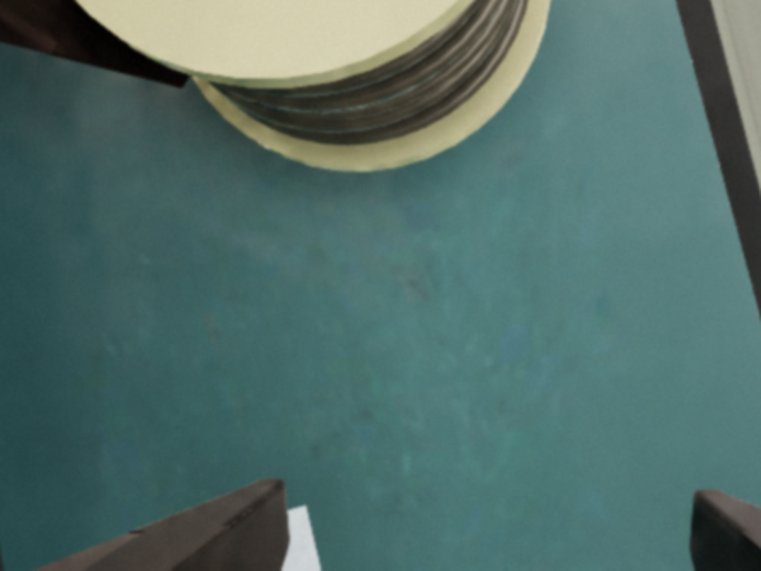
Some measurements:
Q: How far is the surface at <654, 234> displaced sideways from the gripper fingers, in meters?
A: right: 0.041 m
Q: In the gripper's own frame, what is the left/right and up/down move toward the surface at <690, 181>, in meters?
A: right: 0.050 m; up: 0.014 m
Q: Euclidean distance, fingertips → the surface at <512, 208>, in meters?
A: about 0.115 m
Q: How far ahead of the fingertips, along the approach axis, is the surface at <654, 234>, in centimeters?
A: about 11.0 cm
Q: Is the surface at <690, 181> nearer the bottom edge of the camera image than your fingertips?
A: no
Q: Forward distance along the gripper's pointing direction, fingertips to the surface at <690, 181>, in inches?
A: about 4.5 in
